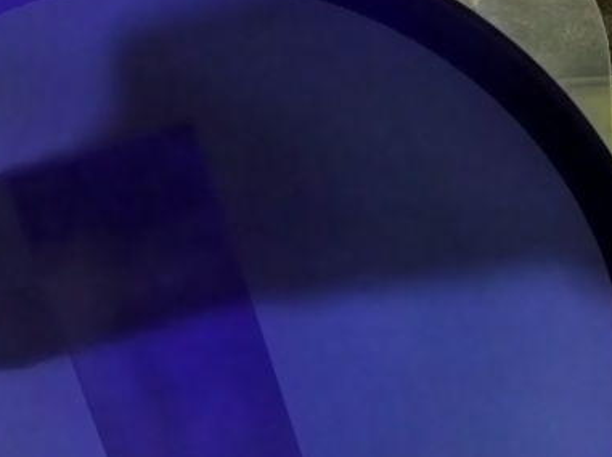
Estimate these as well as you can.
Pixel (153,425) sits 11.4 cm from the camera.
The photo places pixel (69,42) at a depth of 10.1 cm.
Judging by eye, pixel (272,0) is 10.0 cm from the camera.
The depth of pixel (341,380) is 11.3 cm.
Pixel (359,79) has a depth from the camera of 10.2 cm.
